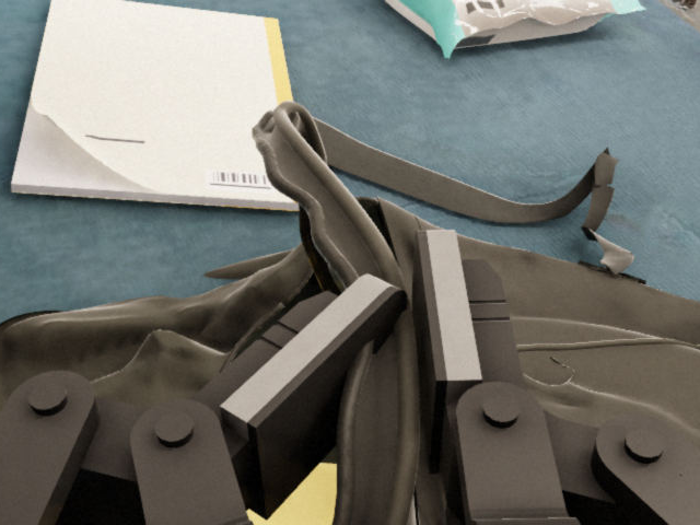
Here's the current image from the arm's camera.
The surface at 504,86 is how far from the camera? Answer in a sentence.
The camera depth at the surface at 504,86 is 635 millimeters.
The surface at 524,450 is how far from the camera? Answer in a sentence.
The camera depth at the surface at 524,450 is 120 millimeters.
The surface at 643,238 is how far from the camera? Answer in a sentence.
The camera depth at the surface at 643,238 is 522 millimeters.
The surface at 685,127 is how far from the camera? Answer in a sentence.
The camera depth at the surface at 685,127 is 643 millimeters.
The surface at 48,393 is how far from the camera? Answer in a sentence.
The camera depth at the surface at 48,393 is 126 millimeters.
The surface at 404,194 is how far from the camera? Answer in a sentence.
The camera depth at the surface at 404,194 is 509 millimeters.
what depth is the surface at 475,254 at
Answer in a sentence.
In this image, the depth of the surface at 475,254 is roughly 434 millimeters.
